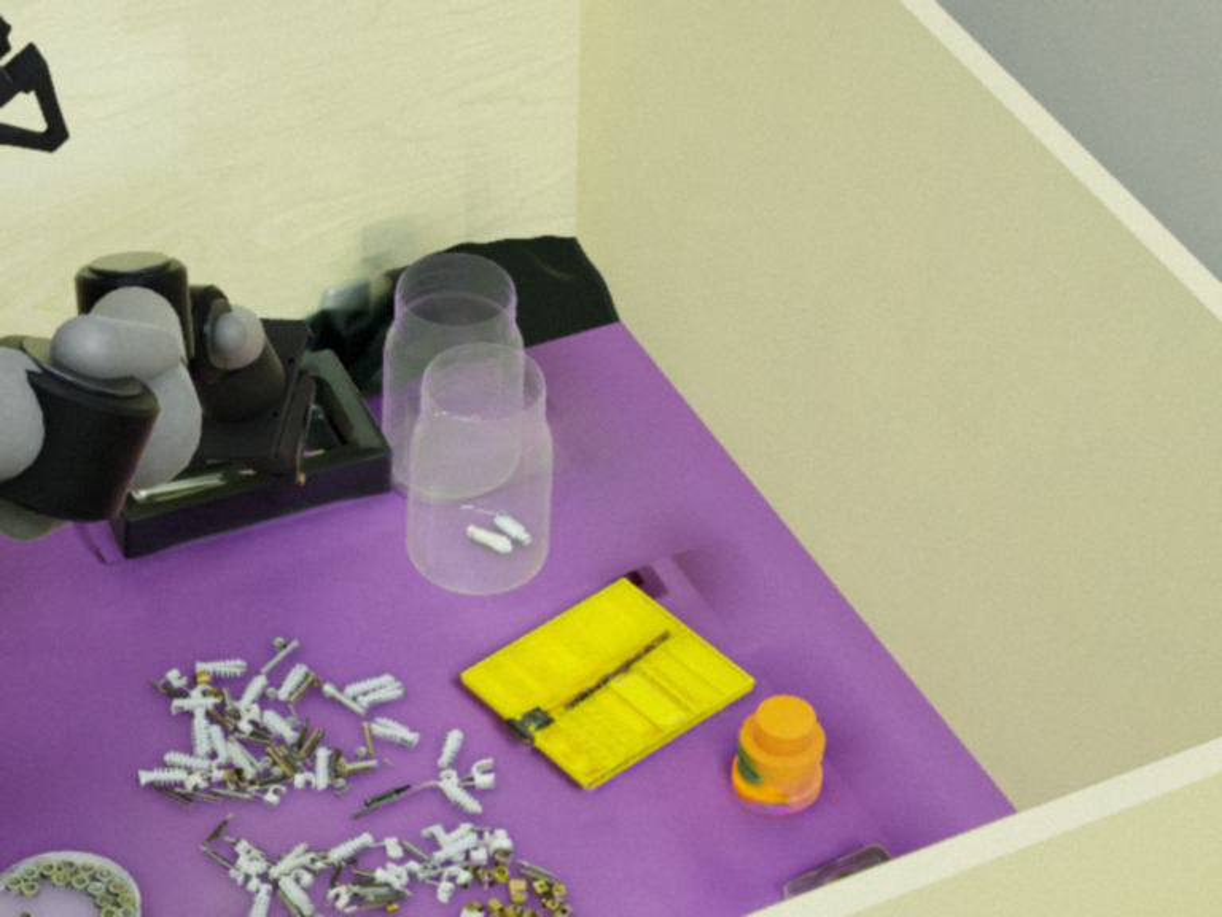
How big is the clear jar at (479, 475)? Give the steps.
Physical span ~ 16.3 cm
Edge pixels: (474, 595), (486, 342)
Span in pixels = sqrt((486 - 474)**2 + (595 - 342)**2) = 253 px
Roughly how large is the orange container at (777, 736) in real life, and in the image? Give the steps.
Physical span ~ 7.3 cm
Edge pixels: (773, 814), (783, 695)
Span in pixels = sqrt((783 - 773)**2 + (814 - 695)**2) = 119 px
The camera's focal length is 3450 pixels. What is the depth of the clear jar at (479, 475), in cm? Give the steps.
Distance from the camera = focal length * physical span / span in pixels = 3450 * 16.3 / 253 = 222.3 cm
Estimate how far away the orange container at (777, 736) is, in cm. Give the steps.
Distance from the camera = focal length * physical span / span in pixels = 3450 * 7.3 / 119 = 211.6 cm
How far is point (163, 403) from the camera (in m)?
1.726
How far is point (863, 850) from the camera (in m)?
2.054
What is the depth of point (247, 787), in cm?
208.0
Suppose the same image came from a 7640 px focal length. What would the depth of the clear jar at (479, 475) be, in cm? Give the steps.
Distance from the camera = focal length * physical span / span in pixels = 7640 * 16.3 / 253 = 492.2 cm
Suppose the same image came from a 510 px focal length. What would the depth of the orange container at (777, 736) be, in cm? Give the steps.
Distance from the camera = focal length * physical span / span in pixels = 510 * 7.3 / 119 = 31.3 cm
